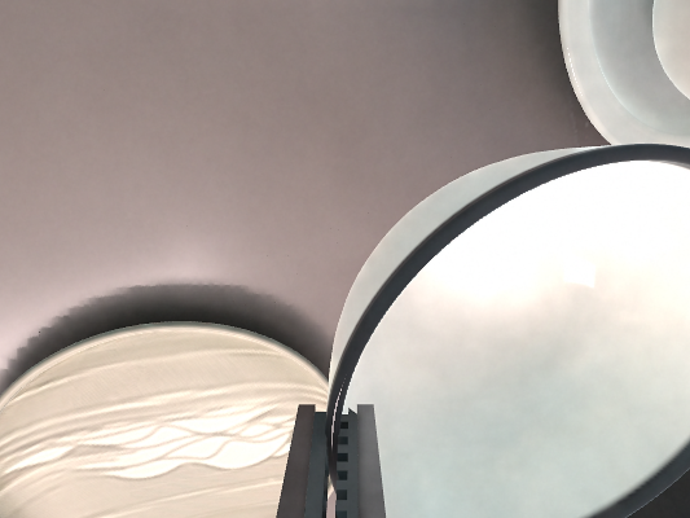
The range from the camera to the spot at pixel (x=73, y=158) is 210 millimetres.
The distance between the lens and the spot at pixel (x=642, y=424) is 141 millimetres.
Between the spot at pixel (x=524, y=303) and the spot at pixel (x=146, y=371), the one that comes first in depth is the spot at pixel (x=524, y=303).
From the lens, the spot at pixel (x=181, y=380) is about 264 millimetres away.
